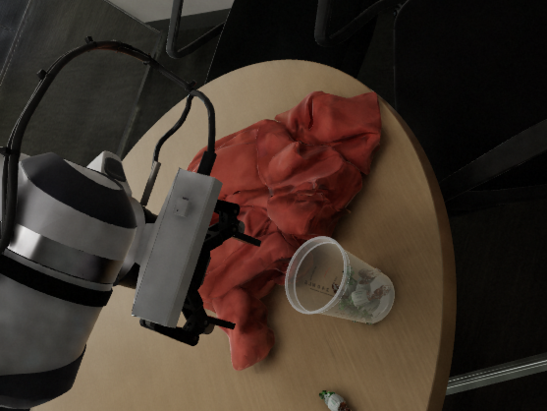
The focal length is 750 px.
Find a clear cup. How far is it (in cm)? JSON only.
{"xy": [374, 298], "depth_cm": 88.2}
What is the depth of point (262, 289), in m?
1.032
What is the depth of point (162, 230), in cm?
64.3
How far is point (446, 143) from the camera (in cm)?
124.5
